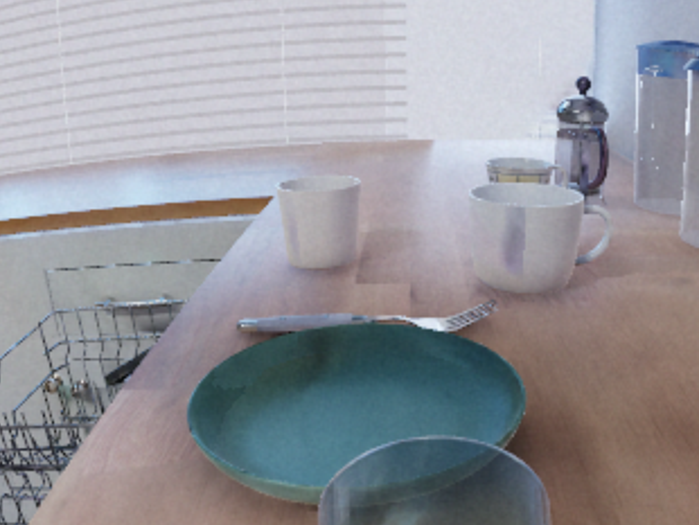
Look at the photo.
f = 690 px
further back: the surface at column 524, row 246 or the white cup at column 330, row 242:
the white cup at column 330, row 242
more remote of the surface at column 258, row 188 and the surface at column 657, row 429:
the surface at column 258, row 188
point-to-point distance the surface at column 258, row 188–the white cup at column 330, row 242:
49 cm
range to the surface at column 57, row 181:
144 cm
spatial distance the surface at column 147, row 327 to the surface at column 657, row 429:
91 cm
